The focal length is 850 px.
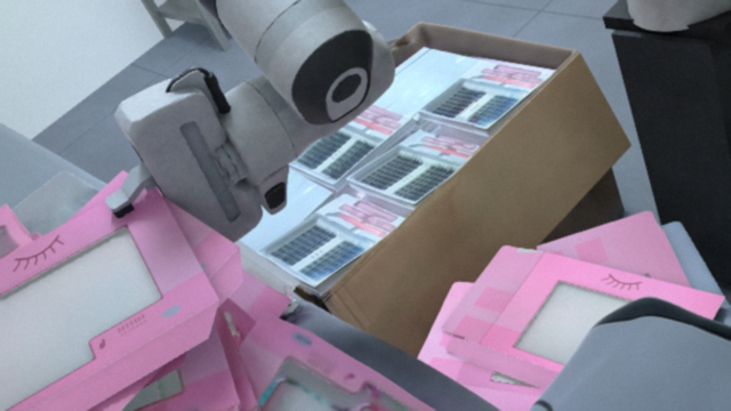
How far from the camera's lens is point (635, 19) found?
1.085m

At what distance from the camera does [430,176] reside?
126.8 centimetres

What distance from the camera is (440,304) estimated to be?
1.193 m

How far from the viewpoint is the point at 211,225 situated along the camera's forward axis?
2.710 ft

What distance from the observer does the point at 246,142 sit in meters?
0.764

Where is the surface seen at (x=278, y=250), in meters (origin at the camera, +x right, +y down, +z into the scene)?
(-0.129, 0.067, 1.256)

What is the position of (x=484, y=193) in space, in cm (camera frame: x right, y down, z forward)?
(17.3, -1.7, 123.1)

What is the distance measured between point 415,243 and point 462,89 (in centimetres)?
33.1

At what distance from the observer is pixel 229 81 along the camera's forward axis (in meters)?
2.585

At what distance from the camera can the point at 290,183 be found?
138.7 cm

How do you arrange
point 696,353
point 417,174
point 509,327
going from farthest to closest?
point 417,174
point 509,327
point 696,353

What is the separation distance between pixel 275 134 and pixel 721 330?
472 mm

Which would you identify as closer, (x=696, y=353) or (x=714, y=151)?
(x=696, y=353)

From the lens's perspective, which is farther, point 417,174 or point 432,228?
point 417,174

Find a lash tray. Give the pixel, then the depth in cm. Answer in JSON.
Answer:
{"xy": [475, 105], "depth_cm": 133.3}

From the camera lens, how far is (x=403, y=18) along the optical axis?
243.0 centimetres

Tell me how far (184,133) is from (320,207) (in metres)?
0.588

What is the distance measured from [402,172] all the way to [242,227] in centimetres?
48.7
